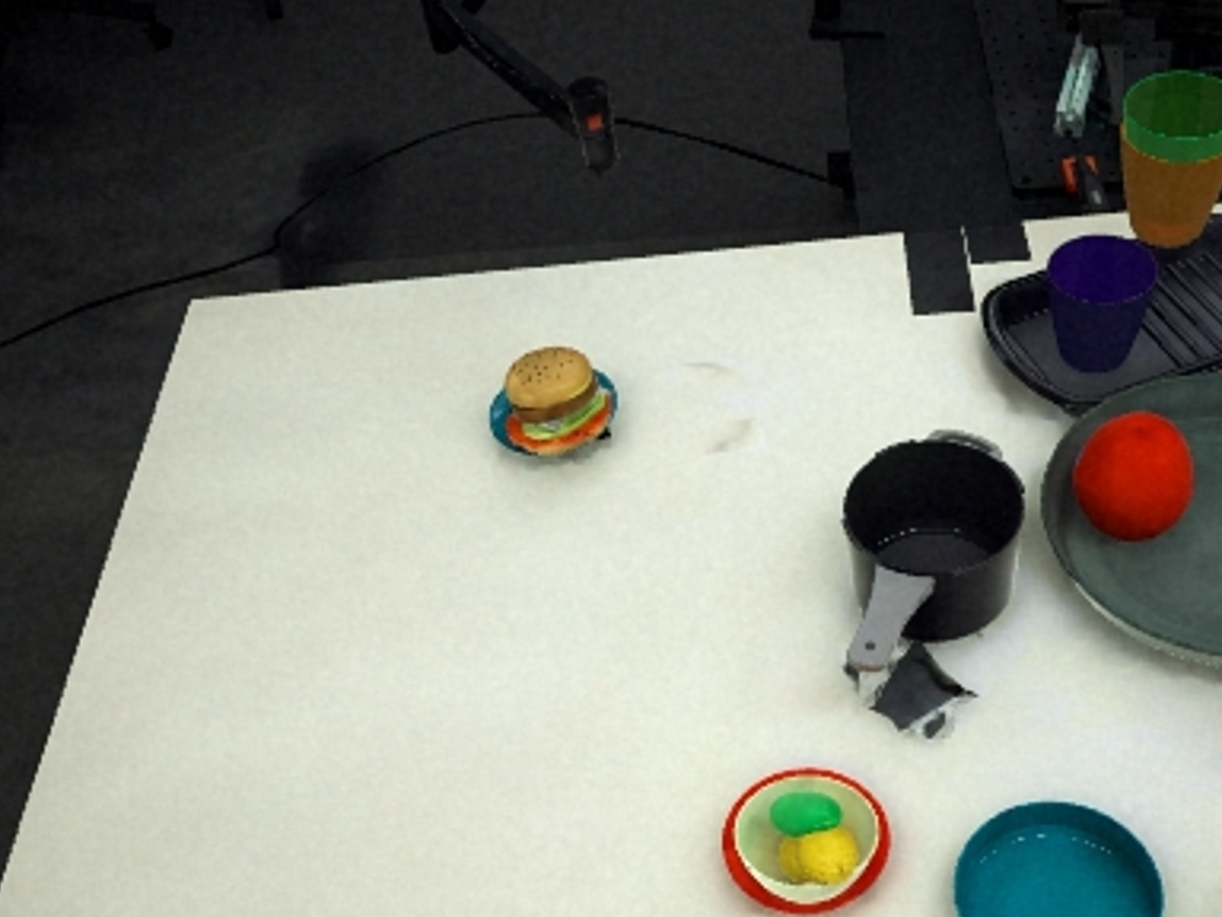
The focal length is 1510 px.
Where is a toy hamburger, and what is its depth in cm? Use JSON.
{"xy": [555, 412], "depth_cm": 108.1}
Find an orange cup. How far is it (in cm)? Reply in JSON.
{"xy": [1159, 192], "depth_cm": 101.9}
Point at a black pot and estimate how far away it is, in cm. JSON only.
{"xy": [962, 561], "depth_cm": 102.6}
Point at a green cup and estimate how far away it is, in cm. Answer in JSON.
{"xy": [1166, 109], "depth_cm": 104.6}
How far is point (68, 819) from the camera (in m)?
0.957
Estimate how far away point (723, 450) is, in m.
1.119
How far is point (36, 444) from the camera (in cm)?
236.1
